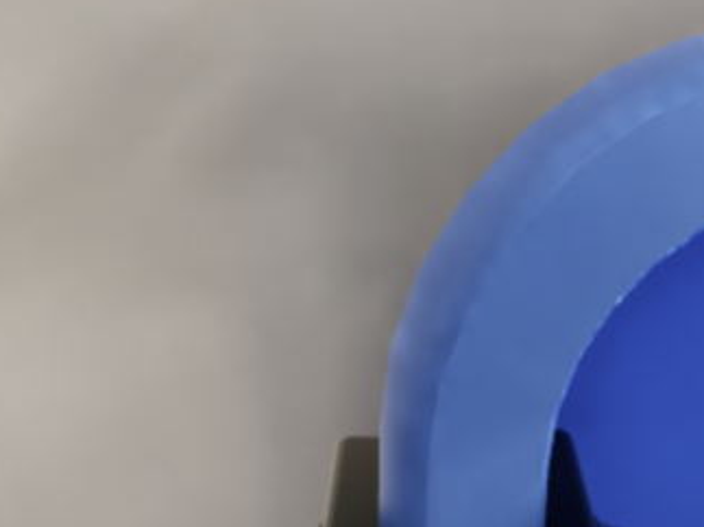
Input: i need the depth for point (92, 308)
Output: around 19.7 centimetres
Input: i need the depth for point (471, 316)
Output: around 13.3 centimetres
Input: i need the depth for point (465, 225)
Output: around 13.5 centimetres
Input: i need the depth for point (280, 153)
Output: around 19.8 centimetres
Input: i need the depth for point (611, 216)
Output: around 13.3 centimetres
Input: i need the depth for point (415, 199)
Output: around 20.5 centimetres
